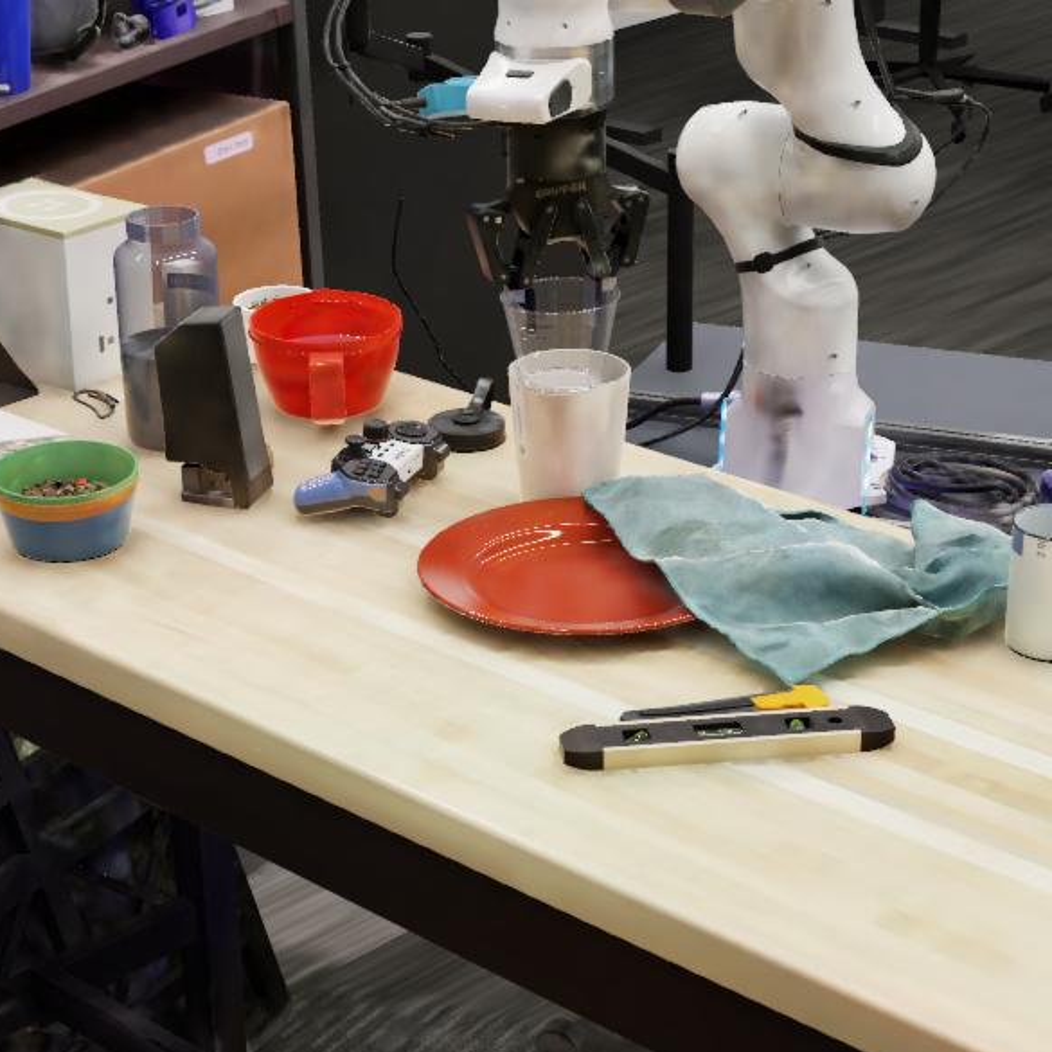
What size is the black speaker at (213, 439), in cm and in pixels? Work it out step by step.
Physical size ≈ 16.5 cm
Opposite edges: (190, 315), (227, 508)
Apparent size = √((227 − 190)² + (508 − 315)²) = 197 px
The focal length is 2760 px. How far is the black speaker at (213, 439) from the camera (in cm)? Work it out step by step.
Distance = focal length × physical size ÷ apparent size = 2760 × 16.5 ÷ 197 = 231.2 cm
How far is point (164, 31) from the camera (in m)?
3.255
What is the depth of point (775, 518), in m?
2.148
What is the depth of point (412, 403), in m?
2.523
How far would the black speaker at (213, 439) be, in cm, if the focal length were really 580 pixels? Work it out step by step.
Distance = focal length × physical size ÷ apparent size = 580 × 16.5 ÷ 197 = 48.6 cm
